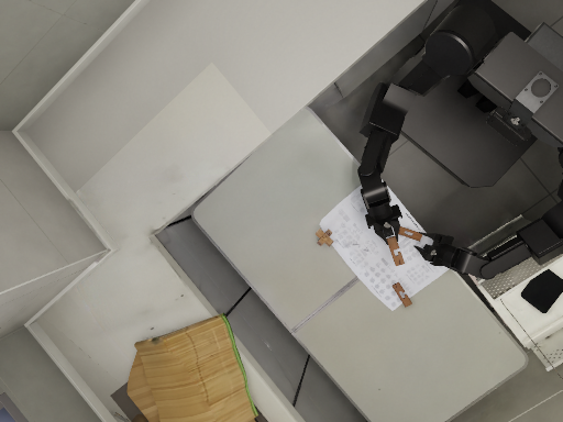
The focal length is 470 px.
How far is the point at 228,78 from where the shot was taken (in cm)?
153.3

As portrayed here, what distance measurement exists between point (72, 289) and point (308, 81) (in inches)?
45.19

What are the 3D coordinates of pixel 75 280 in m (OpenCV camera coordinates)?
(-0.745, 0.252, 1.695)

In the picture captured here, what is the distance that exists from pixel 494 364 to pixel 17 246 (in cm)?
157.4

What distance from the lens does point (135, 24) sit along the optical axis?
5.135 feet

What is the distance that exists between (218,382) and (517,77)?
1311mm

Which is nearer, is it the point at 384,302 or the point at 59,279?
the point at 59,279

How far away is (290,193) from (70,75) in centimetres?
85.3

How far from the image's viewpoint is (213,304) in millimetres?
1782

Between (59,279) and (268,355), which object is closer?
(59,279)

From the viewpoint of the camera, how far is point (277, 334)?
6.773 ft

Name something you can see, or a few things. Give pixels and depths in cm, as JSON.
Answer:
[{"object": "wooden burr stick", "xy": [398, 262], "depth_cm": 141.8}, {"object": "light tan board", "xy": [192, 368], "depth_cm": 162.8}, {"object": "sink", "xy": [120, 398], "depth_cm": 177.9}]

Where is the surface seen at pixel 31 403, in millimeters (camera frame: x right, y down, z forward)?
(-844, 651, 1583)

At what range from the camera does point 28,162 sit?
5.308ft

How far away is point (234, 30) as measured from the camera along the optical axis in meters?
1.507

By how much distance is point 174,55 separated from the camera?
1.556 metres

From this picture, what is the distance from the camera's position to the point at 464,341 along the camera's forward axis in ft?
5.362

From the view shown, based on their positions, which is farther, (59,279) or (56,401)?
(56,401)
